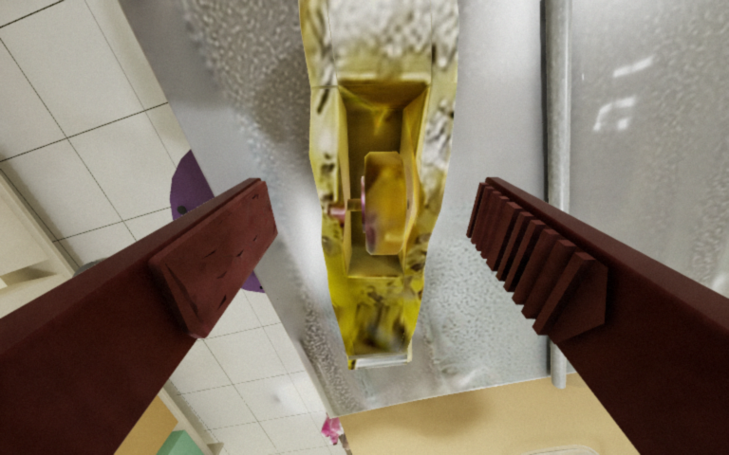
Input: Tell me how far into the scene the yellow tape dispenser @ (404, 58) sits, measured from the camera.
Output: 0.068 meters or so.
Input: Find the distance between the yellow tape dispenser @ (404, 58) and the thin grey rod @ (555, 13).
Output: Estimated: 0.099 meters.
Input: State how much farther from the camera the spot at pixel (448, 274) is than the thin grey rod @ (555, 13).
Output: Something like 0.058 meters.
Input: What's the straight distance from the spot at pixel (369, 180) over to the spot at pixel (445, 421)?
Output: They're about 0.266 meters apart.
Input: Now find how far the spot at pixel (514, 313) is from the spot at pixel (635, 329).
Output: 0.170 meters or so.
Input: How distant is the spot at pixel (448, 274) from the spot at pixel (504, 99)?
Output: I get 0.115 meters.
